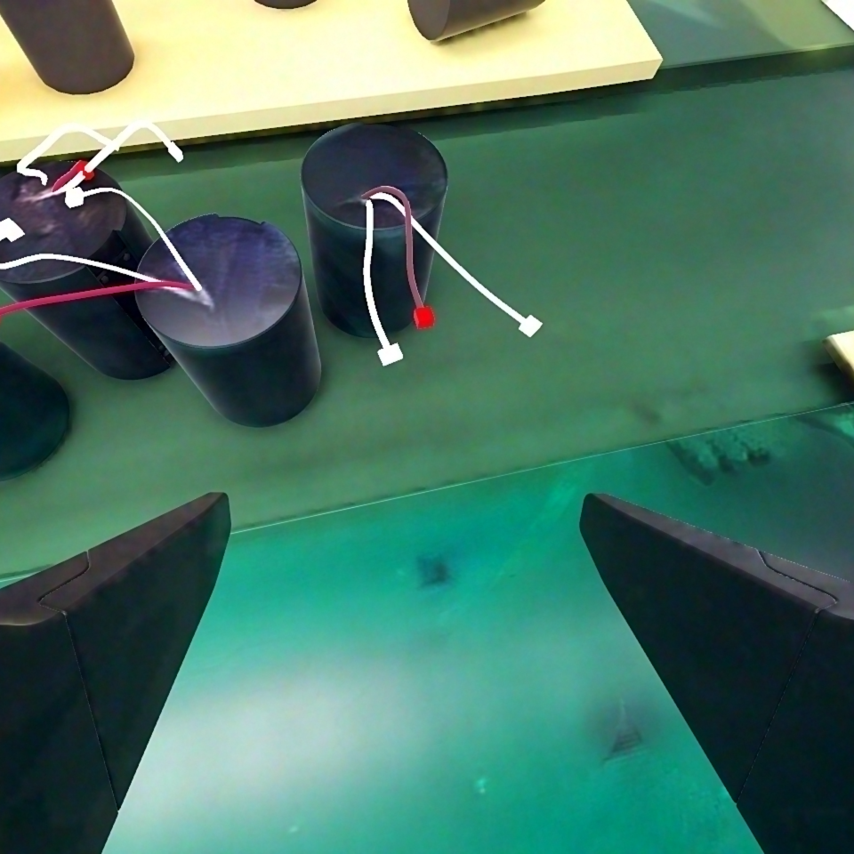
- What side-to-side motion aligns the claw with the black cylinder at 226,286?
A. 72 millimeters to the right
B. 72 millimeters to the left
- B.
- Determine how far the end effector tips are from the spot at pixel 483,624.
A. 88 millimeters
B. 51 millimeters
C. 152 millimeters
D. 30 millimeters
- C.
- how much distance between gripper fingers and the spot at pixel 685,339
A. 587 millimeters
B. 160 millimeters
C. 306 millimeters
D. 83 millimeters
- C.
- Project the fingertip-to-black cylinder at 226,286 vector onto the approach axis: how long is it?
A. 242 millimeters
B. 117 millimeters
C. 501 millimeters
D. 56 millimeters
- B.
- I need the distance from the fingertips to the spot at pixel 396,59.
A. 403 millimeters
B. 193 millimeters
C. 842 millimeters
- A.
